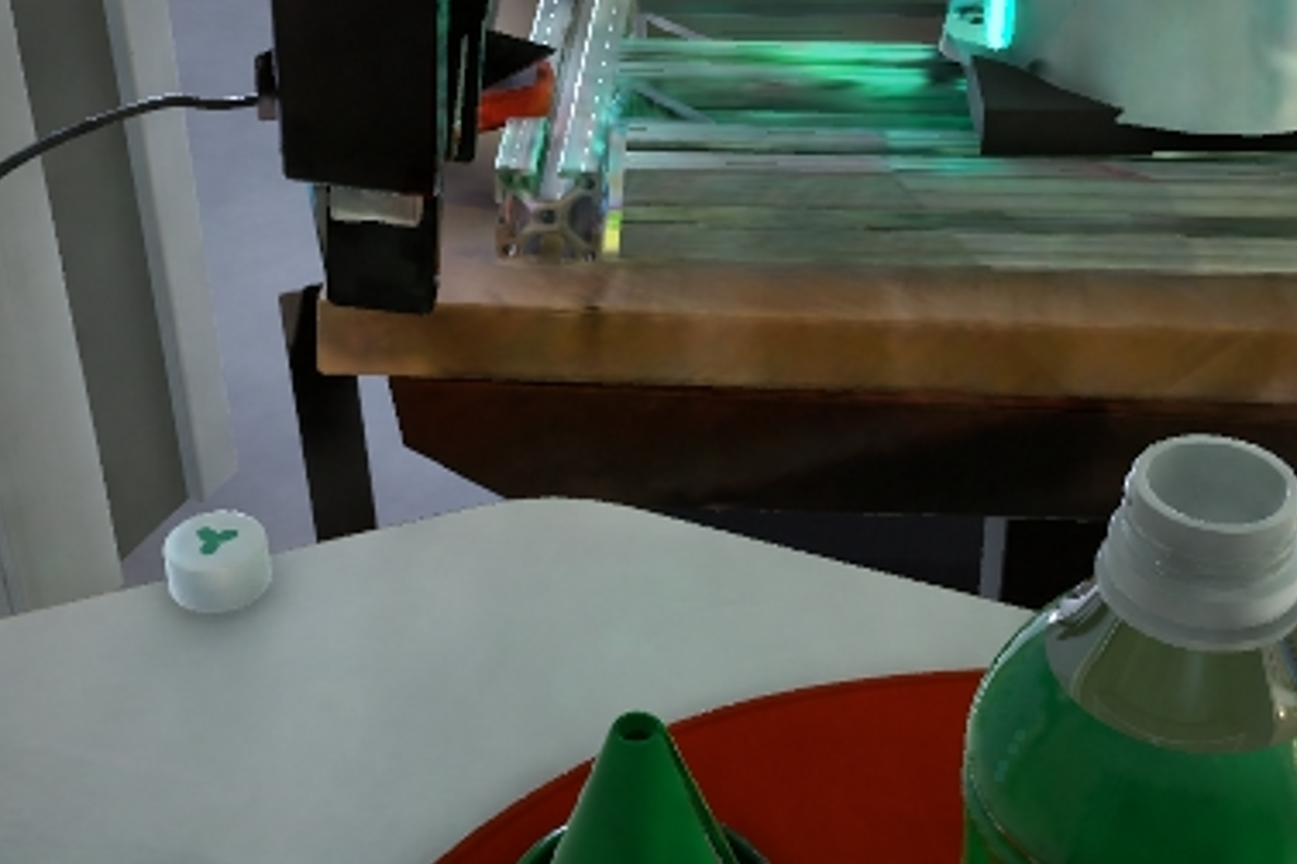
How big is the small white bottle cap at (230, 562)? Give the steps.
Real size ≈ 3.0 cm
Edge pixels: (165, 562), (267, 562)
Size in pixels = 267 − 165 = 102 px
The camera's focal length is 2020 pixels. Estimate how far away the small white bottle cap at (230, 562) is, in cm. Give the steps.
Distance from the camera = focal length × real size / size in pixels = 2020 × 3.0 / 102 = 59.4 cm
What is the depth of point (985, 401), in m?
0.72
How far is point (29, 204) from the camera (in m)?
1.50
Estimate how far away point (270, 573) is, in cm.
61.5
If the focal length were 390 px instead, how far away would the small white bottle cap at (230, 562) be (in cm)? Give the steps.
Distance from the camera = focal length × real size / size in pixels = 390 × 3.0 / 102 = 11.5 cm
